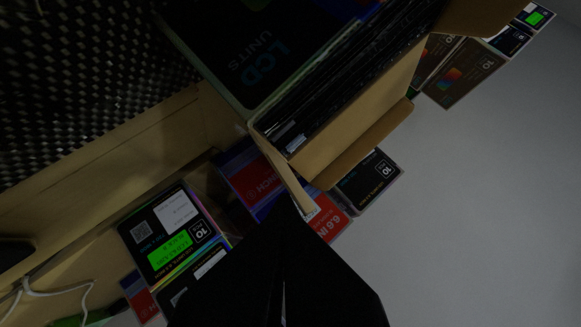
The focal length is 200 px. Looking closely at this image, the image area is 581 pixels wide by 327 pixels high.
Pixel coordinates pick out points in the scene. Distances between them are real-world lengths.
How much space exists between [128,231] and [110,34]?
22.3 centimetres

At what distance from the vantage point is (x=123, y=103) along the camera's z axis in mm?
148

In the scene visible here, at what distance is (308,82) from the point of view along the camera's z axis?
0.111 meters

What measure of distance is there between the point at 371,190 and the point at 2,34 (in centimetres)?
31.7

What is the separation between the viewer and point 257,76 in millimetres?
100

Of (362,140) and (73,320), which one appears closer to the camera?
(362,140)

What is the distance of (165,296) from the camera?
22.6cm

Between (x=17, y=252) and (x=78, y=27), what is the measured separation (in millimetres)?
195

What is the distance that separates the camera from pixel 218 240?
0.250 metres

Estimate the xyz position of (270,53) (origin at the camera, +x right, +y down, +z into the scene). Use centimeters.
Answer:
(-1.0, -5.4, 10.0)

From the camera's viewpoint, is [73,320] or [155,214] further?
[73,320]

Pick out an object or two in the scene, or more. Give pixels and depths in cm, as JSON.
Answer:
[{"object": "white cable", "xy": [25, 284], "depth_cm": 21.6}, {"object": "black box", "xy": [471, 54], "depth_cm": 44.7}]

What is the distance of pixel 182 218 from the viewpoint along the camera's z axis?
0.839ft

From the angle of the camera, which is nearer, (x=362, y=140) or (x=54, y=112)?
(x=54, y=112)

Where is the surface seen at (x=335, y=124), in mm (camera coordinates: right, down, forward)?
(43, -37, 194)

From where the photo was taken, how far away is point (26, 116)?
117mm

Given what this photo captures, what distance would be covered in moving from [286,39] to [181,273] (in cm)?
26.1

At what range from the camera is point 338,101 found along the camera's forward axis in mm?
169
